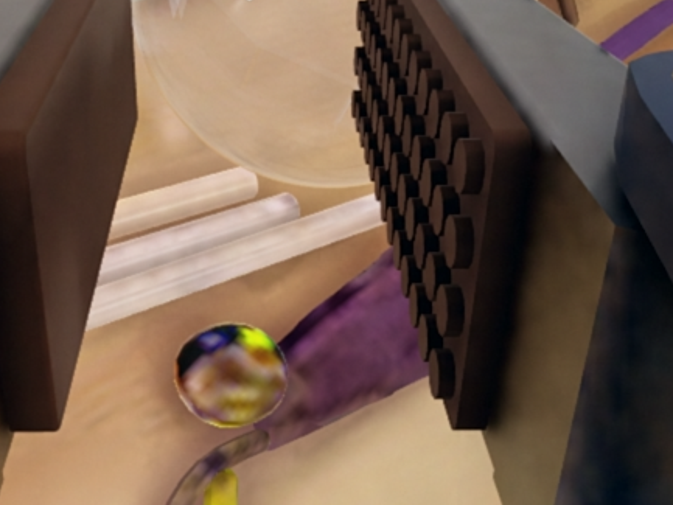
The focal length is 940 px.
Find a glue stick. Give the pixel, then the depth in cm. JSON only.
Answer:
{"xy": [129, 289], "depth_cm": 17.7}

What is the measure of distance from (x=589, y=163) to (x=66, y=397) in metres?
0.04

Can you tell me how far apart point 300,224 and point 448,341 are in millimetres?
138

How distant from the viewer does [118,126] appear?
86 mm

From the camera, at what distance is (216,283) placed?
189mm

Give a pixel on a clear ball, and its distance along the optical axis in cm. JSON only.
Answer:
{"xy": [265, 162], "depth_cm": 17.5}

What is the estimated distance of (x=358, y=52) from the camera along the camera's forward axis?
0.10 meters

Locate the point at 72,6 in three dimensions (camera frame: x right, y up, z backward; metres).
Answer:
(-0.020, 0.018, -0.069)

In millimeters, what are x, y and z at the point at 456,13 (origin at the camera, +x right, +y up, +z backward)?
(8, 17, -68)

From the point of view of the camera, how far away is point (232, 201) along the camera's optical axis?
198 millimetres

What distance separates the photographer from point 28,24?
0.06 metres

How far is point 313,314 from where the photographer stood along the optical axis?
0.622 ft

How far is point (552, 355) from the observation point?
1.85 inches

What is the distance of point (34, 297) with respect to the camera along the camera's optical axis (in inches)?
2.04

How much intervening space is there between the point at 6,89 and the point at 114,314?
0.13m
